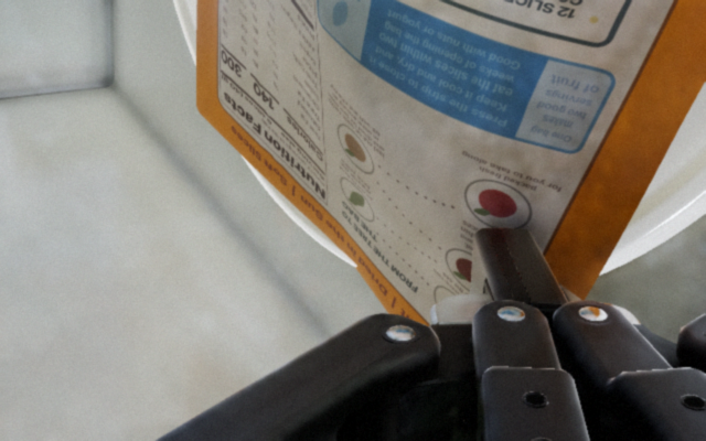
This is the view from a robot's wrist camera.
Does reaching the point at [267, 322] mean moving the hand left or right?
Answer: left
left or right of the gripper, the point at [54, 363]?
Answer: left
Teleop question: on the wrist feed, do I drive up or down to aim at the point at [54, 363]?
Answer: down
Where is the point at [121, 350] vertically relative to where my hand is pointing, in the wrist camera image? A rough figure will do. Spell it out.
Answer: five centimetres down
Up or down, going by the wrist camera, to point the end effector at the point at [267, 322]?
Answer: down
